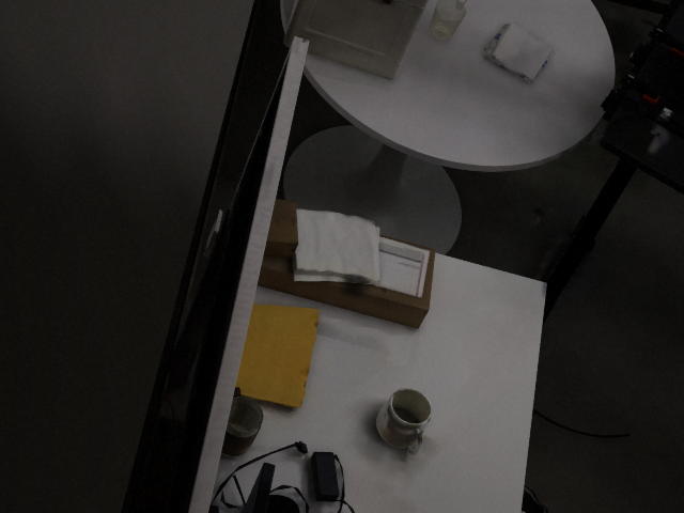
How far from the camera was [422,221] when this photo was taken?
5.699 m

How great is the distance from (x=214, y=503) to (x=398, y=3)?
1.373 metres

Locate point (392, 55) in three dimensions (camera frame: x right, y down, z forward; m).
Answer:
(0.127, -0.504, 4.920)

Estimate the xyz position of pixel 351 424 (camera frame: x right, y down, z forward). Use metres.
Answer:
(0.020, 0.371, 4.332)

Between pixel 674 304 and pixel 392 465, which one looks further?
pixel 674 304

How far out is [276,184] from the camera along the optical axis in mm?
3926

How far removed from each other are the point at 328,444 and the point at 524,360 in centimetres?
55.8

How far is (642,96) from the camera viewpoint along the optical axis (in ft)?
15.942

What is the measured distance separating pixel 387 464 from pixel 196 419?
1.770ft

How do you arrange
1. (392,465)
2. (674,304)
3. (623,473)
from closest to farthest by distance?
(392,465), (623,473), (674,304)

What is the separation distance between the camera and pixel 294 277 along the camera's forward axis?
4.422m

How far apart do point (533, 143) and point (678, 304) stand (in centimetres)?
105.6

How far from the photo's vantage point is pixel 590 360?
18.376 feet

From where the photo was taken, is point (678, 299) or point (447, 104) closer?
point (447, 104)

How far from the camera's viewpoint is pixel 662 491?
539.9cm

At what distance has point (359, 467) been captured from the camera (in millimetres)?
4272

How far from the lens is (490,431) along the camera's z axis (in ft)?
14.513
